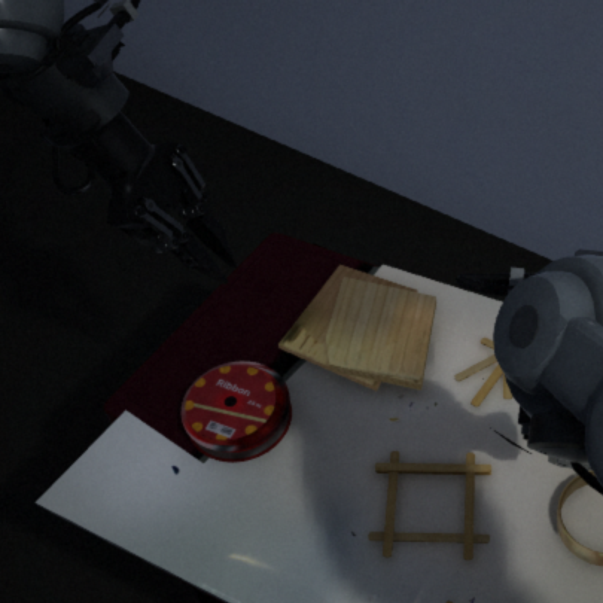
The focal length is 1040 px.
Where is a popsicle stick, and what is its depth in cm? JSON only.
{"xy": [402, 469], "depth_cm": 100.7}
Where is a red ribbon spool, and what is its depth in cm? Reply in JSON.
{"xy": [227, 408], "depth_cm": 103.5}
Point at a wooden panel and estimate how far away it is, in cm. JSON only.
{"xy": [399, 337], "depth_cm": 109.0}
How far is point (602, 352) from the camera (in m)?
0.477
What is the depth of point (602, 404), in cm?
46.3
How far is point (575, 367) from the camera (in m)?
0.488
